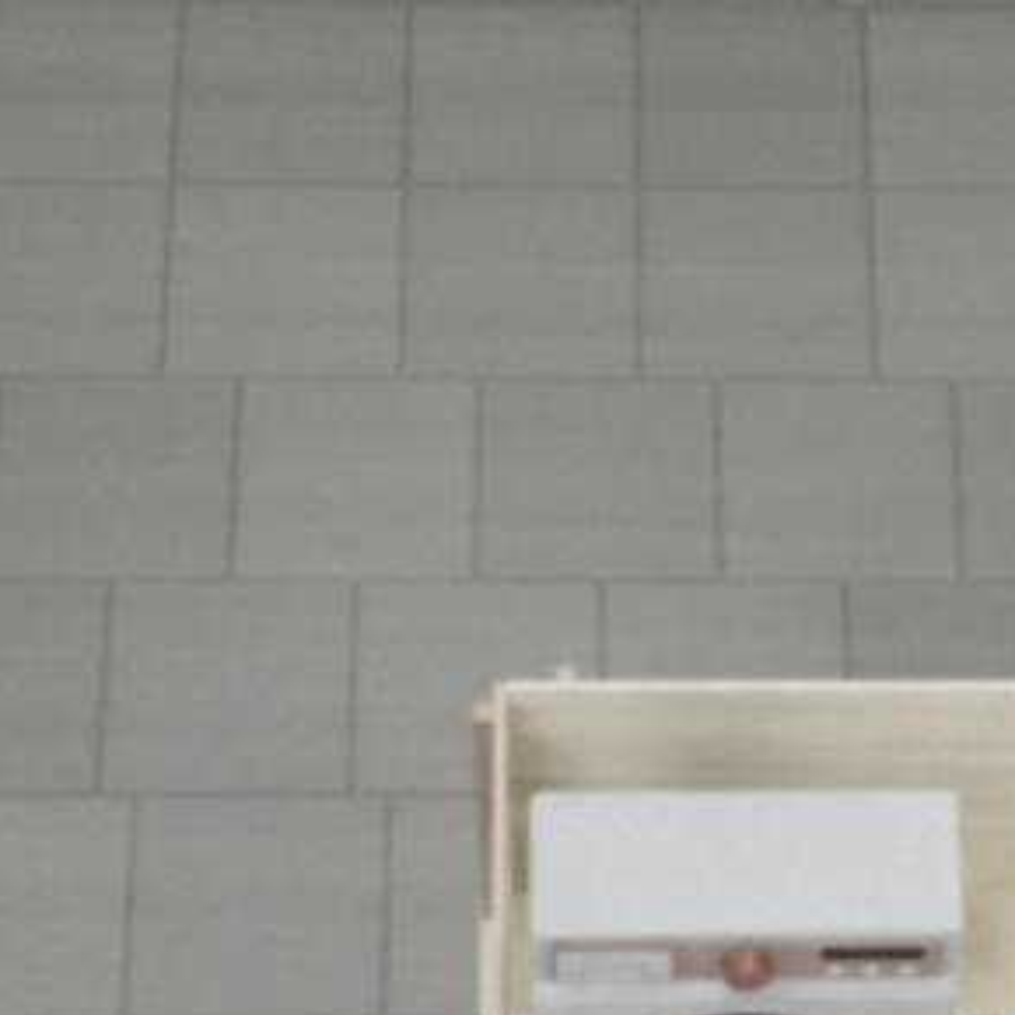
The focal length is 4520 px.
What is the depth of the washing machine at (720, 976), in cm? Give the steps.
Physical size ~ 37.6 cm
Edges: (532, 976), (959, 976)
Size in the image = 959 - 532 = 427 px
Distance from the camera = focal length * physical size / size in the image = 4520 * 37.6 / 427 = 398.0 cm
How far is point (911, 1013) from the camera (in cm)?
402.6
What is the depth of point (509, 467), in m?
5.733
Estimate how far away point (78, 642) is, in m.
5.573
